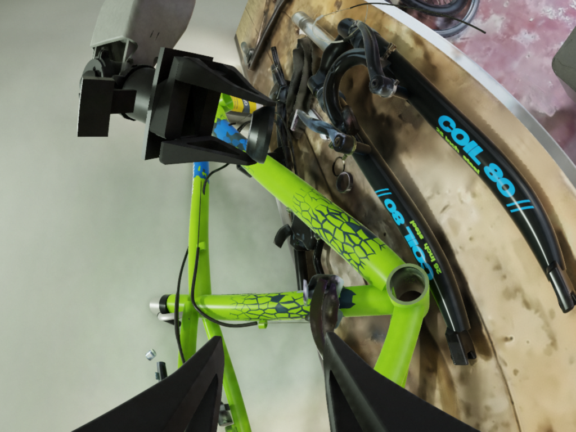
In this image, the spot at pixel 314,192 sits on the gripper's right.
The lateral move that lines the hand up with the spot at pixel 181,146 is eight centimetres left.
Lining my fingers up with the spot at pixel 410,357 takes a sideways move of twelve centimetres right.
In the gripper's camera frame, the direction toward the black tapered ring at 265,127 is up.
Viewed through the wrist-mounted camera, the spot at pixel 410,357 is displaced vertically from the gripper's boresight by eleven centimetres down.
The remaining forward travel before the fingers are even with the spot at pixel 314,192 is twenty-nine centimetres.
